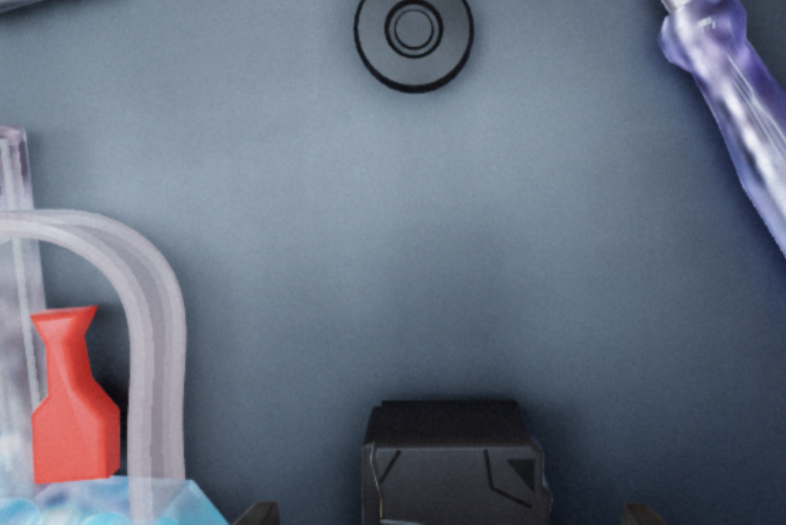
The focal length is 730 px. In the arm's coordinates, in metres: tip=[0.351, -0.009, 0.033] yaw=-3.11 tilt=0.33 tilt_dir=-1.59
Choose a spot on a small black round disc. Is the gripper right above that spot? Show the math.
Small black round disc: pixel (412, 29)
Where the gripper would land: (450, 523)
Offset right in the picture: about -0.007 m
Offset up in the picture: about 0.077 m
Picture right, in the arm's axes = (cos(yaw), sin(yaw)) = (cos(-3.11), sin(-3.11)) = (-1.000, -0.032)
Picture up, in the arm's axes = (-sin(yaw), cos(yaw)) = (0.032, -1.000)
Move = offset right * picture right + offset up * picture up = -0.007 * (-1.000, -0.032) + 0.077 * (0.032, -1.000) = (0.009, -0.077) m
Target = tip + move = (0.351, -0.009) + (0.009, -0.077) = (0.360, -0.086) m
Distance to move = sqrt(0.009^2 + (-0.077)^2) = 0.078 m
Lined up (within 0.02 m)? 0.078 >= 0.02, so no
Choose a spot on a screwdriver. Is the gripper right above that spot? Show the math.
Screwdriver: pixel (742, 91)
Where the gripper would land: (450, 523)
Offset right in the picture: about 0.047 m
Offset up in the picture: about 0.067 m
Picture right, in the arm's axes = (cos(yaw), sin(yaw)) = (cos(-3.11), sin(-3.11)) = (-1.000, -0.032)
Picture up, in the arm's axes = (-sin(yaw), cos(yaw)) = (0.032, -1.000)
Move = offset right * picture right + offset up * picture up = 0.047 * (-1.000, -0.032) + 0.067 * (0.032, -1.000) = (-0.045, -0.069) m
Target = tip + move = (0.351, -0.009) + (-0.045, -0.069) = (0.306, -0.078) m
Distance to move = sqrt((-0.045)^2 + (-0.069)^2) = 0.082 m
Lined up (within 0.02 m)? 0.082 >= 0.02, so no
